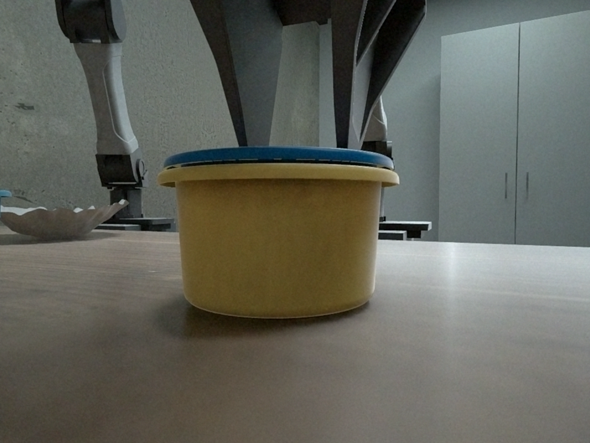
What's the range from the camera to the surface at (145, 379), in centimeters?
7.8 centimetres
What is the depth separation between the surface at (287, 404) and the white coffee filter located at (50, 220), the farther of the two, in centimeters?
30.9 centimetres
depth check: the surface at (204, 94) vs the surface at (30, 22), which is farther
The surface at (204, 94)
